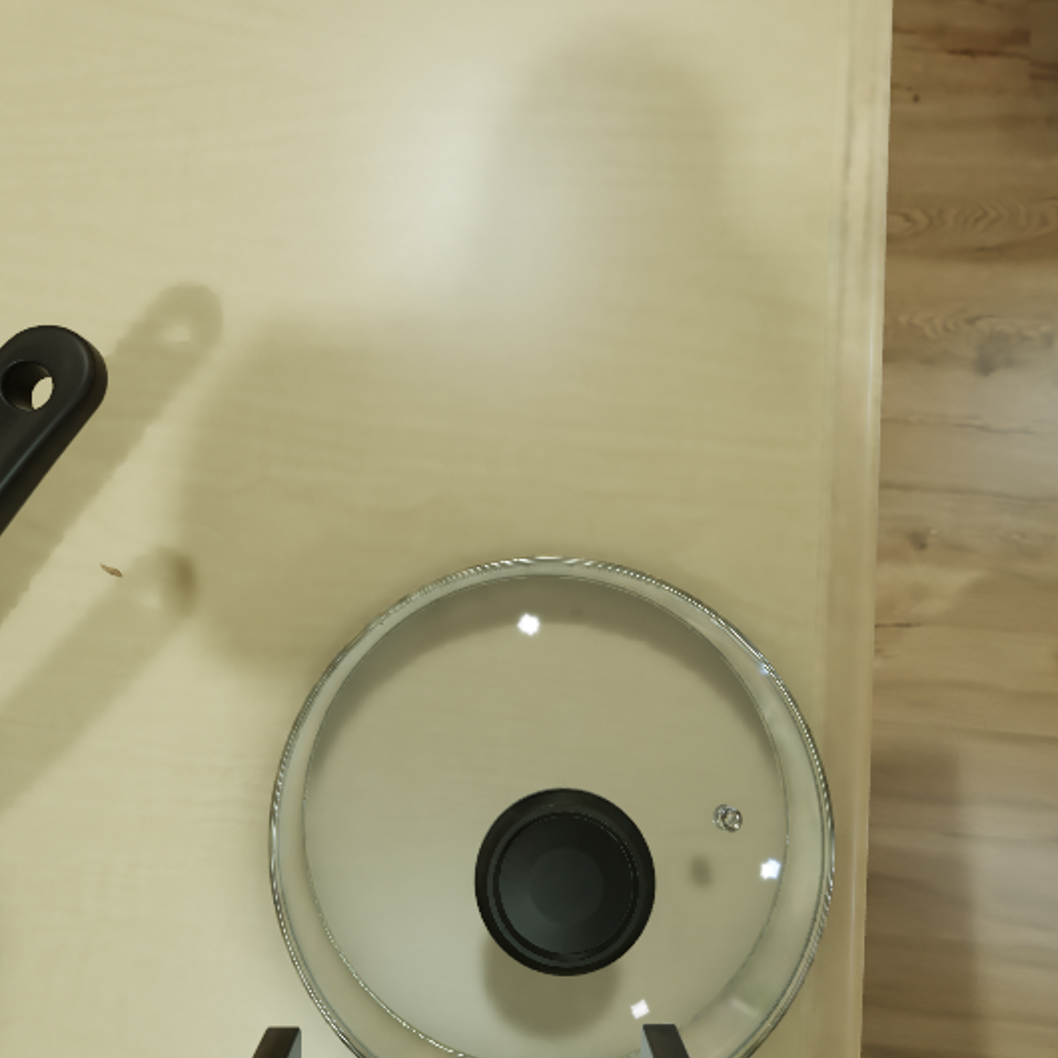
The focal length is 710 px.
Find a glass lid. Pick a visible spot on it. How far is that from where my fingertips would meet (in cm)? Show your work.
Where the fingertips would meet: at (472, 1047), depth ≈ 16.1 cm
Glass lid: at (601, 717), depth ≈ 24.7 cm
Ahead = object depth - fingertip depth = 24.7 - 16.1 = 8.6 cm
Right of the fingertips ≈ 4.3 cm
Down from the fingertips ≈ -5.7 cm
Straight-line distance = √(ahead² + right² + down²) = √(8.6² + 4.3² + (-5.7)²) = 11.2 cm
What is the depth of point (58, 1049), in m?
0.29
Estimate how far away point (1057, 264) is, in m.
1.10
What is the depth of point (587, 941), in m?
0.21
